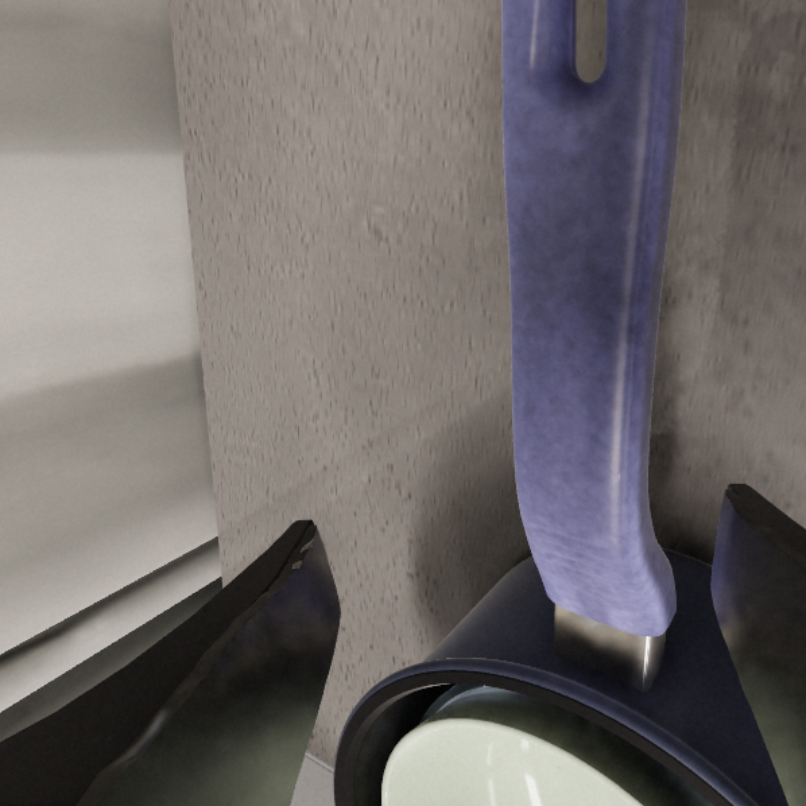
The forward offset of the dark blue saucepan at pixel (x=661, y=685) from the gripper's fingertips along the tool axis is 3.8 centimeters.
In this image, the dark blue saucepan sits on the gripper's right.
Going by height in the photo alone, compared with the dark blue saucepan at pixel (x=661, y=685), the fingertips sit higher.
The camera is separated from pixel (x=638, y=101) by 11.7 centimeters.
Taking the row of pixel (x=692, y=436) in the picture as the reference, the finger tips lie below it.
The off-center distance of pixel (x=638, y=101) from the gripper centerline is 1.8 centimeters right.
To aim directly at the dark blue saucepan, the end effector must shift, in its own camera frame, down.
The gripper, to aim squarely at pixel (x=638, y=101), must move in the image up.
